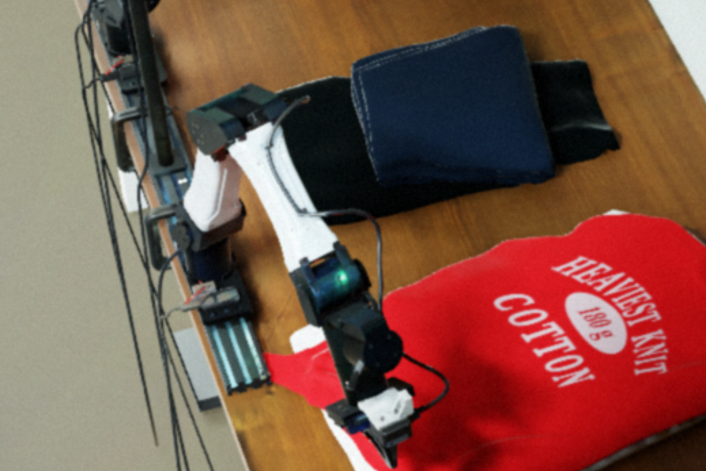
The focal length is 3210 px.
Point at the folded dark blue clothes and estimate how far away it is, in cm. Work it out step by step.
Location: (445, 125)
Endpoints: (366, 141), (537, 98)
Apparent size = sqrt((537 - 366)^2 + (141 - 98)^2) = 176 px
True size ≈ 25.2 cm
Depth = focal length * true size / apparent size = 3210 * 25.2 / 176 = 459.6 cm
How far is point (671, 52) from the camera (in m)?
4.731
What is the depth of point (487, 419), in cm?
417.4
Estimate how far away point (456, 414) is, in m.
4.184
